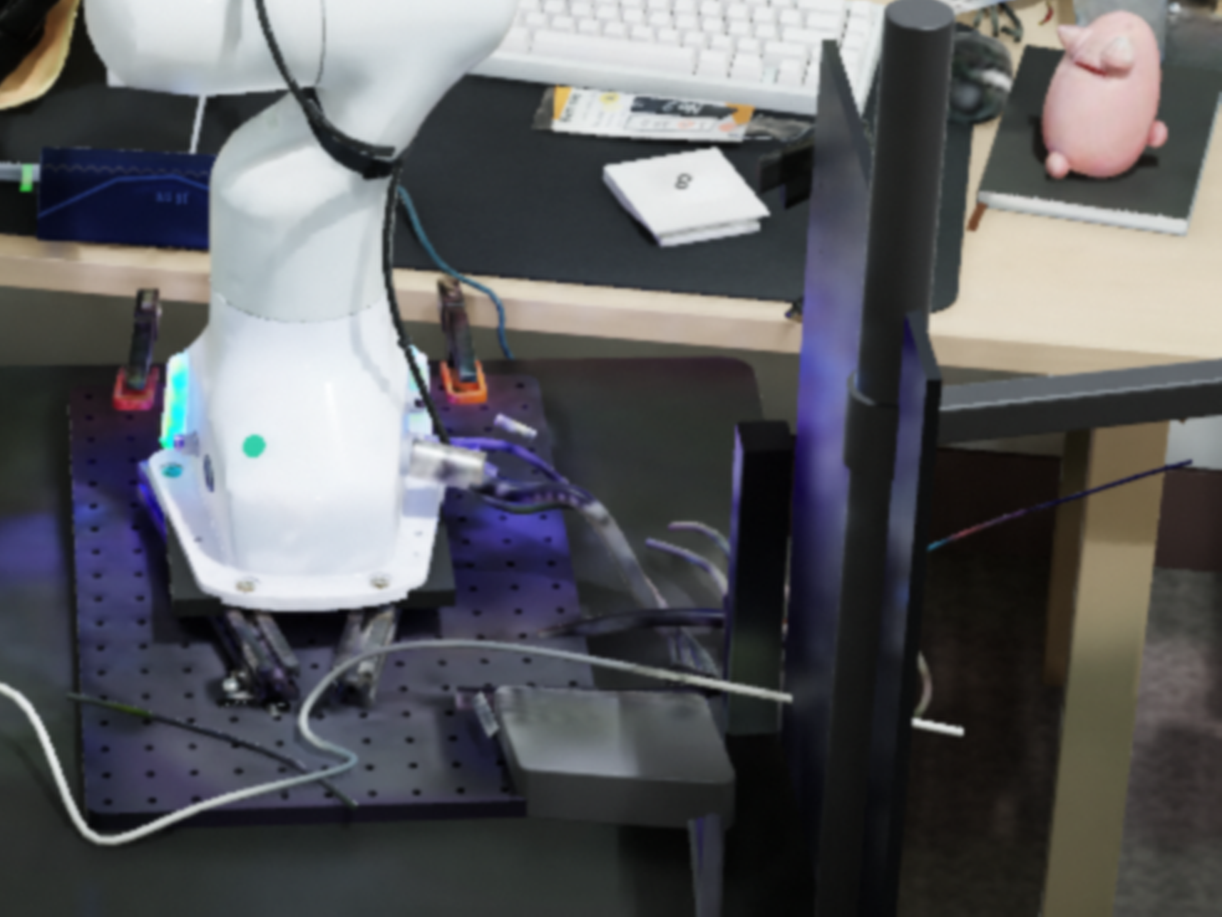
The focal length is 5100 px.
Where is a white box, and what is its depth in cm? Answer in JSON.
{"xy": [676, 202], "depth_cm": 344.9}
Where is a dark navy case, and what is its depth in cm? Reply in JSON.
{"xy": [73, 212], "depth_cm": 341.2}
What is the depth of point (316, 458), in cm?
304.3
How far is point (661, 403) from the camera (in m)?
3.324
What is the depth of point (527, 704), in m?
2.984
